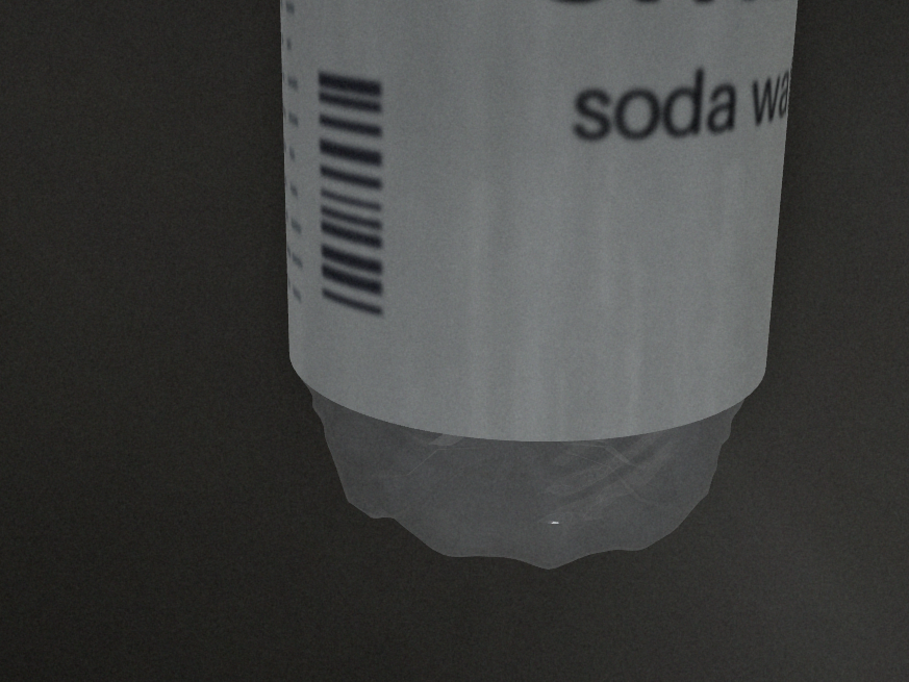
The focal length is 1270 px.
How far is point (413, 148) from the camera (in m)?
0.128
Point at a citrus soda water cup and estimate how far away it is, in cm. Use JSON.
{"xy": [446, 95], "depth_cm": 12.5}
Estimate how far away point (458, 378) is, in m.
0.133
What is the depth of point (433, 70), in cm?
12.5
